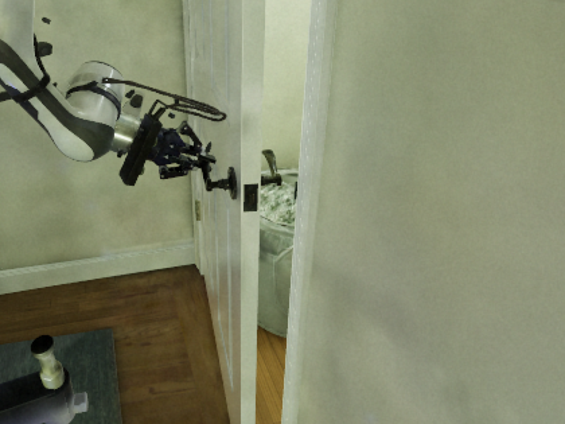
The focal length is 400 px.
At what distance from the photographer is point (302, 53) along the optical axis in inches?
62.39

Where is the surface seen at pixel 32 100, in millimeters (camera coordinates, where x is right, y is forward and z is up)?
(-356, 471, 158)

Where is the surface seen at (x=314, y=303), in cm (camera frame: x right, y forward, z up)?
(2.1, 81.0, -14.5)

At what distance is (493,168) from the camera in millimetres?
416

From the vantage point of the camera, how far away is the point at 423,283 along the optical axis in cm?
53.4

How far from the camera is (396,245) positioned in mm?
559

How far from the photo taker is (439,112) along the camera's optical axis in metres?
0.447

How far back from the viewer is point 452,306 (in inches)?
19.83

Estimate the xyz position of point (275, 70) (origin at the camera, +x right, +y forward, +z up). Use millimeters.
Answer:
(-66, 1575, 568)

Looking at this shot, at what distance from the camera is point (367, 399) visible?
70.9 cm

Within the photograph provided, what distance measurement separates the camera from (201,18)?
999 millimetres

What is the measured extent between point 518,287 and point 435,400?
20.1 centimetres

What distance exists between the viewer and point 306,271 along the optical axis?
785 millimetres
